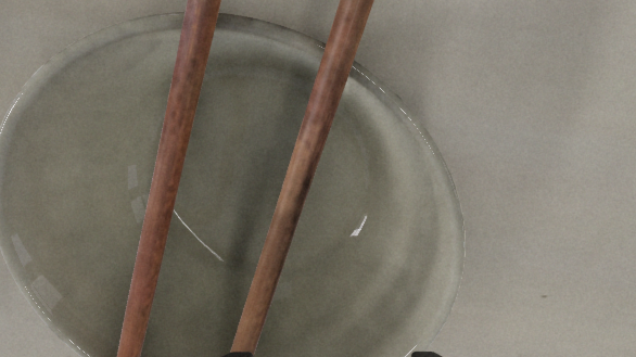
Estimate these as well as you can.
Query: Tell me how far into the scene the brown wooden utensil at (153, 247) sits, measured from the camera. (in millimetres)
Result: The brown wooden utensil at (153, 247) has a depth from the camera of 159 millimeters.
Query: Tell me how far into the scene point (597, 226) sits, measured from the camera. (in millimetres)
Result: Point (597, 226) has a depth from the camera of 214 millimeters.
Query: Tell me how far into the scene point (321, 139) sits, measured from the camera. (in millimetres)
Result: Point (321, 139) has a depth from the camera of 140 millimeters.
